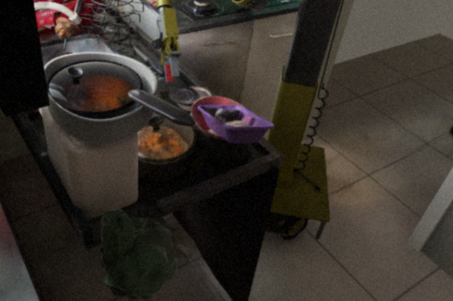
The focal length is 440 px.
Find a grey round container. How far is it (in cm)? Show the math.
Position in the image: (91, 135)
Edges: (51, 116), (143, 127)
Size in the image = √((143 − 51)² + (127 − 116)²) = 93 px
Actual size ≈ 18.2 cm
Depth = focal length × actual size / size in the image = 440 × 18.2 / 93 = 86.1 cm
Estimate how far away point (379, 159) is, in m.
2.701
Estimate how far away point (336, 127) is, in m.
2.918
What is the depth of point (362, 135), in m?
2.879
